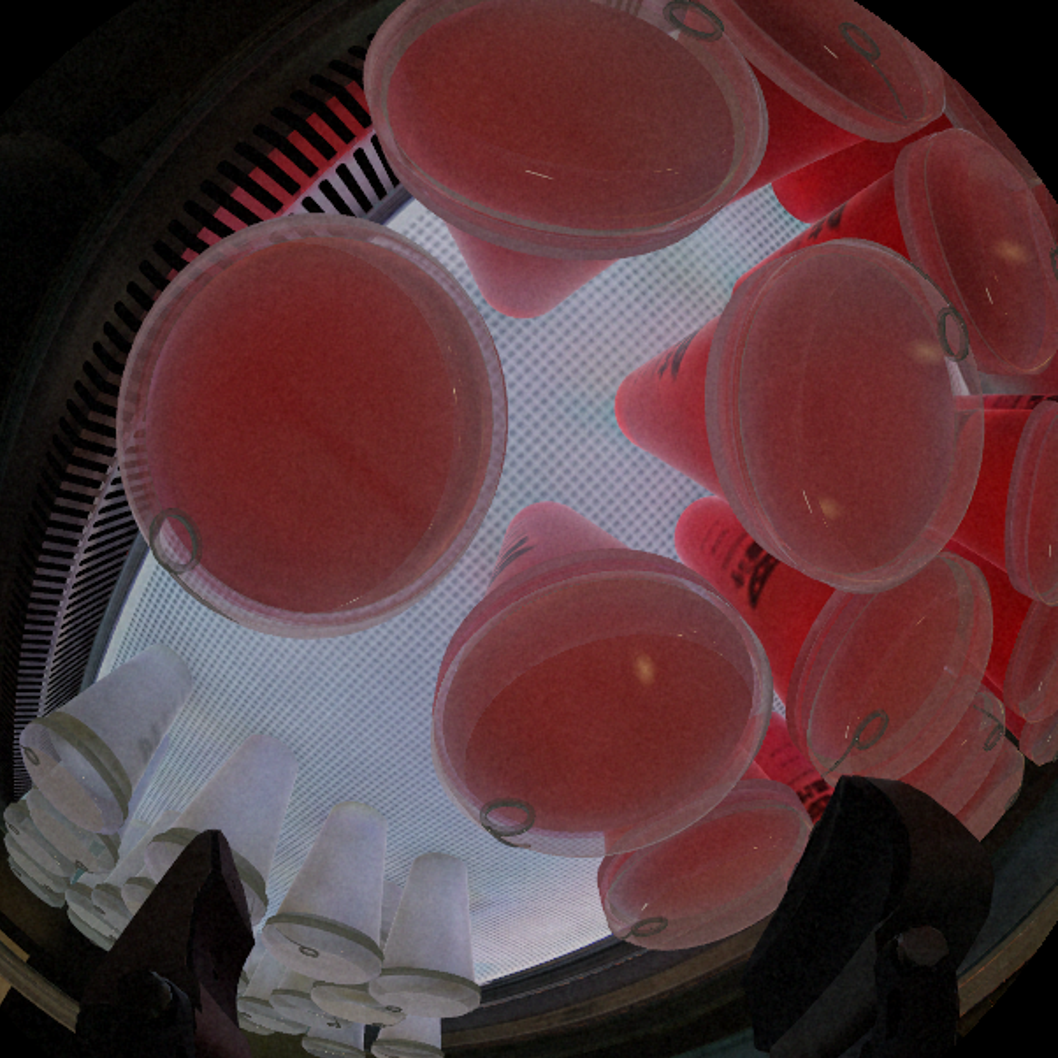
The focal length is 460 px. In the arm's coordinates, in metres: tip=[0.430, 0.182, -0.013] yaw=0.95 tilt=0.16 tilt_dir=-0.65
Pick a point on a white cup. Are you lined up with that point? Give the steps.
White cup: pixel (92, 733)
Going straight down, the gripper lands at: (512, 787)
Offset right in the image ≈ -0.254 m
Offset up in the image ≈ -0.078 m (measured in the arm's xy plane; from this camera angle, the point appears above the landing spot)
Image right, in the arm's axes = (cos(yaw), sin(yaw)) = (cos(0.95), sin(0.95)) = (0.582, 0.813)
Image up, in the arm's axes = (-sin(yaw), cos(yaw)) = (-0.813, 0.582)
Move = offset right * image right + offset up * image up = -0.254 * (0.582, 0.813) + (-0.078) * (-0.813, 0.582) = (-0.084, -0.252) m
New position = tip + move = (0.430, 0.182) + (-0.084, -0.252) = (0.346, -0.070) m
Length of the move = sqrt((-0.084)^2 + (-0.252)^2) = 0.266 m
Lined up (within 0.02 m)? 0.266 >= 0.02, so no
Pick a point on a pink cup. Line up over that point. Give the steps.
Pink cup: pixel (543, 672)
Going straight down, the gripper lands at: (512, 787)
Offset right in the image ≈ 0.006 m
Offset up in the image ≈ 0.033 m
Image right, in the arm's axes = (cos(yaw), sin(yaw)) = (cos(0.95), sin(0.95)) = (0.582, 0.813)
Image up, in the arm's axes = (-sin(yaw), cos(yaw)) = (-0.813, 0.582)
Move = offset right * image right + offset up * image up = 0.006 * (0.582, 0.813) + 0.033 * (-0.813, 0.582) = (-0.023, 0.024) m
New position = tip + move = (0.430, 0.182) + (-0.023, 0.024) = (0.407, 0.206) m
Length of the move = sqrt((-0.023)^2 + 0.024^2) = 0.033 m
Lined up to begin with (within 0.02 m)? 0.033 >= 0.02, so no
